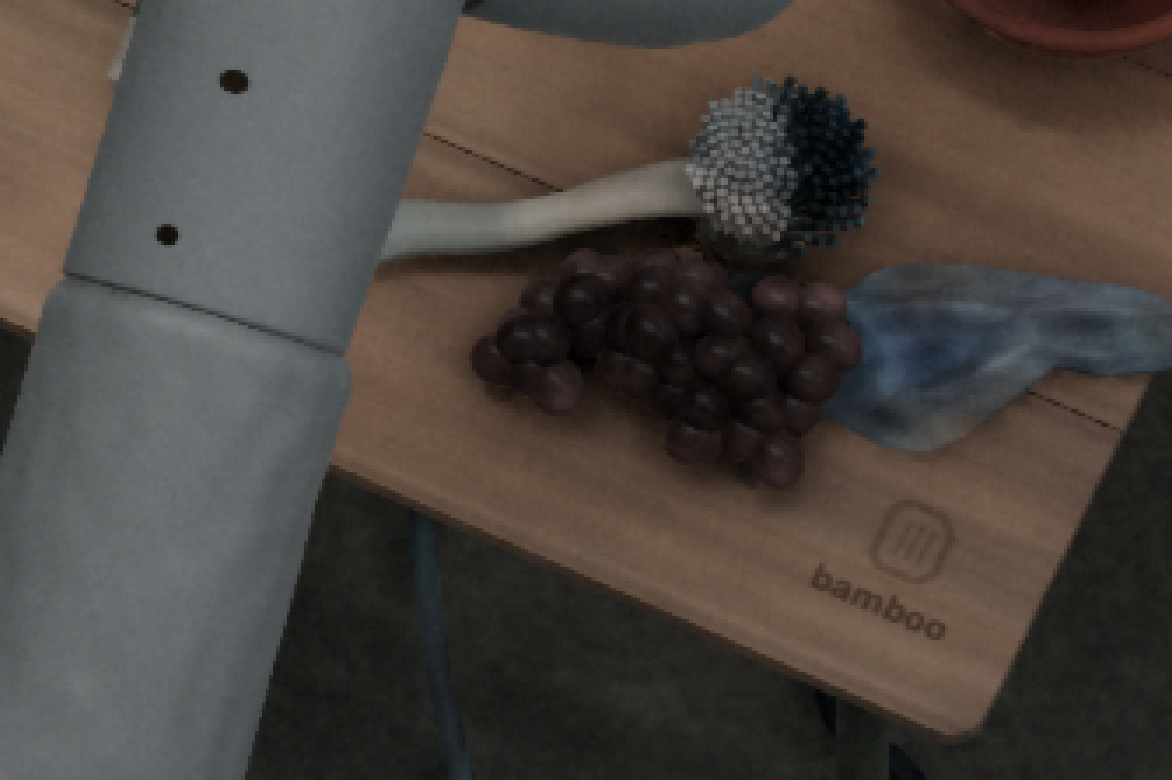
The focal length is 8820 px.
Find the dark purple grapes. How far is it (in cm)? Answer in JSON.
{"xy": [715, 358], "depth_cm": 356.2}
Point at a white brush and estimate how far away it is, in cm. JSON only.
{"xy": [753, 215], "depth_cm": 358.8}
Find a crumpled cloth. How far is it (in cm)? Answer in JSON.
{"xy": [984, 344], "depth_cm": 359.3}
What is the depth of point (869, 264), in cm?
361.5
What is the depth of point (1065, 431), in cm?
358.3
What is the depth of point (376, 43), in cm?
317.7
